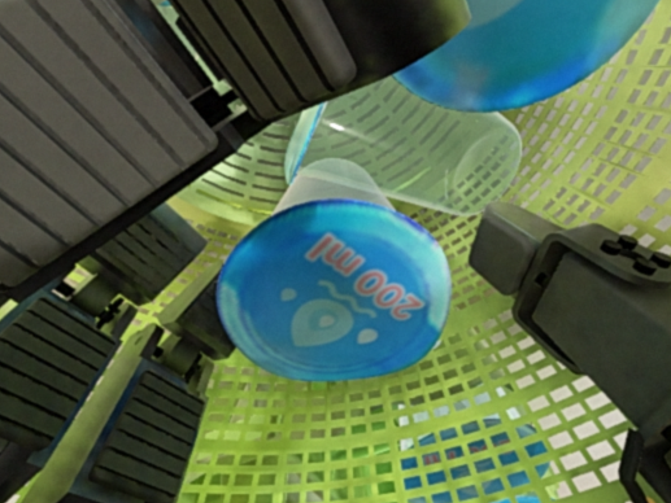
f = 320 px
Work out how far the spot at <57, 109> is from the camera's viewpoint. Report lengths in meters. 0.033 m
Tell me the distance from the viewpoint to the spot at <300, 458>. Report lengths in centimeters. 20.3 cm
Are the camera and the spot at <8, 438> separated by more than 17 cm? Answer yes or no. No
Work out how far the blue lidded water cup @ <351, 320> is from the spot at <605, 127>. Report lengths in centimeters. 11.4 cm
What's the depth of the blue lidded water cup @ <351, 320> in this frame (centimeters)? 10.4 cm
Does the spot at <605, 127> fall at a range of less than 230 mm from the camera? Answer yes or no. Yes
